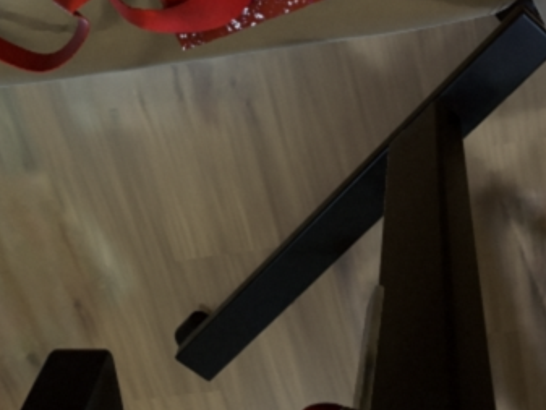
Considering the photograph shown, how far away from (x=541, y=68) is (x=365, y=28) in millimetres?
492

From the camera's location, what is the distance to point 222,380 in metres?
1.242

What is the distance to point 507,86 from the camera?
33.73 inches

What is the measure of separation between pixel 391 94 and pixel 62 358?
900 millimetres

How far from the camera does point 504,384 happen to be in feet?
3.826

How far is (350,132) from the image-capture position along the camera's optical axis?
100.4 cm

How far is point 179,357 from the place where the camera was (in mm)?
1120

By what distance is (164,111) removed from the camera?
1.031 meters

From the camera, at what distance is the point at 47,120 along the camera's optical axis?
41.95 inches

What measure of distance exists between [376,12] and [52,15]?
0.199 m

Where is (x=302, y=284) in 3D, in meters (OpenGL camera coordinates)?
(0.039, -0.101, -1.031)

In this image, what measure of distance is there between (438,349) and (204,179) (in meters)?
0.599

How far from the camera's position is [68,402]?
0.093 meters

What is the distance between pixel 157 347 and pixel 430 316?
0.737 meters

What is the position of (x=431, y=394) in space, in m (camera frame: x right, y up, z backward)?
(0.098, -0.117, -0.494)

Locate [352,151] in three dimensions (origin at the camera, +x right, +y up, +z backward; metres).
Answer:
(0.102, 0.069, -1.017)

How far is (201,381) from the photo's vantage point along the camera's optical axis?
1.249m
